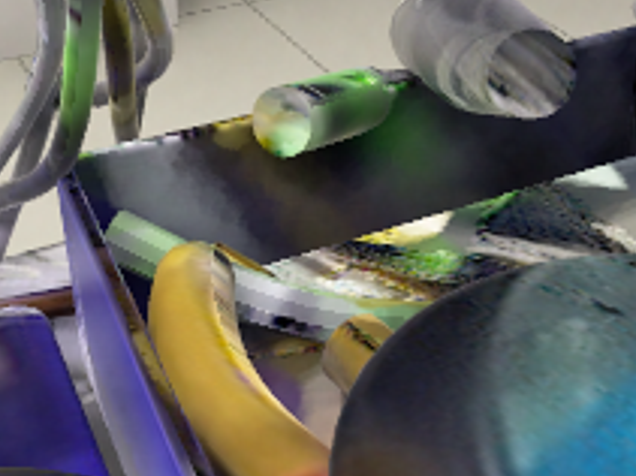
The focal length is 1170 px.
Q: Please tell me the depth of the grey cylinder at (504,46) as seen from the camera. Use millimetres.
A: 150
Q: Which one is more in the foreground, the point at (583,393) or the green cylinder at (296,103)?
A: point at (583,393)
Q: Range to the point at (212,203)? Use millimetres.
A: 194
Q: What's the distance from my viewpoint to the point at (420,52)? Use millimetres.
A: 187
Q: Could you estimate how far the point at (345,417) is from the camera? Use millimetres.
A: 104
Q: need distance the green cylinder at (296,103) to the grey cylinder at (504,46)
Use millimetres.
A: 40
